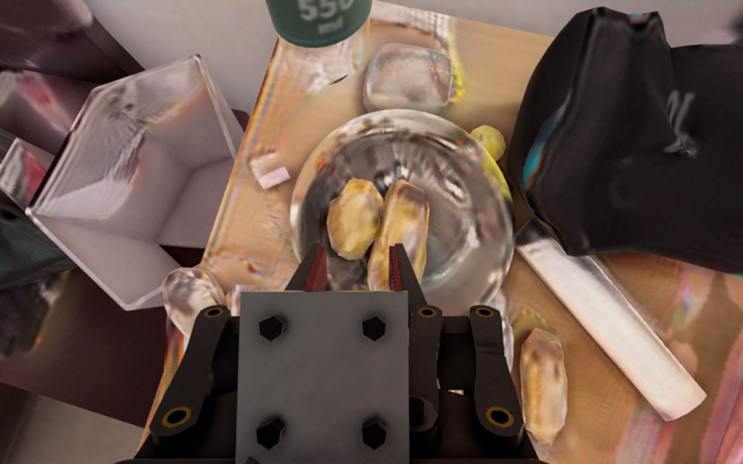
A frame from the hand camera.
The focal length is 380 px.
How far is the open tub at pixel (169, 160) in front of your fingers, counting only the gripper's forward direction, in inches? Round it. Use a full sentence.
The approach-axis offset between the TCP and the open tub at pixel (169, 160) is 10in.
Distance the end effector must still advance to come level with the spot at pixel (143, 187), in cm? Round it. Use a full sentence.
Looking down the gripper's axis, the fingertips are behind the spot at pixel (143, 187) by 23cm.
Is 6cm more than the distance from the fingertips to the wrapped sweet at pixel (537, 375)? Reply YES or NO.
NO
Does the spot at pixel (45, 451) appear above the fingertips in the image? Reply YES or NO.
NO.
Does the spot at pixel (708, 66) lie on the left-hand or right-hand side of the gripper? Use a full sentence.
For alignment with the spot at pixel (708, 66), the direction of travel is right.
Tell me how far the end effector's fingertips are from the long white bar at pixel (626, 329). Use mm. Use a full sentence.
From the end effector fingertips to the long white bar at pixel (626, 329) it is 179mm.
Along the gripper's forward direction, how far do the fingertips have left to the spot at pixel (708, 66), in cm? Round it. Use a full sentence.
In the pointing direction, the distance still to close between the jaws and the spot at pixel (708, 66) is 4cm.
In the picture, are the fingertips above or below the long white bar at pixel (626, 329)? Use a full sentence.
The fingertips appear above the long white bar at pixel (626, 329) in the picture.
